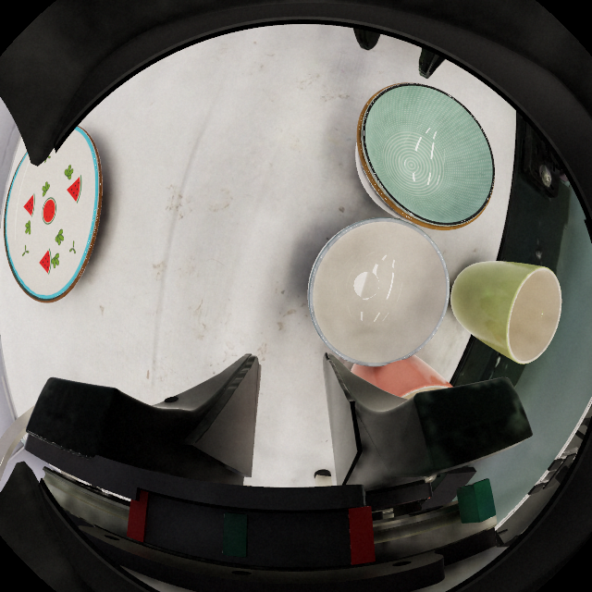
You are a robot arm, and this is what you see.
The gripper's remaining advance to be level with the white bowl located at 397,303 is 81 mm.
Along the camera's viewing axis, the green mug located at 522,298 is 198 mm out.
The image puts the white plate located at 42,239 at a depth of 208 mm.
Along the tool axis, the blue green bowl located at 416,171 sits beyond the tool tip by 132 mm.
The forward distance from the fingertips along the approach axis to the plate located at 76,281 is 81 mm.
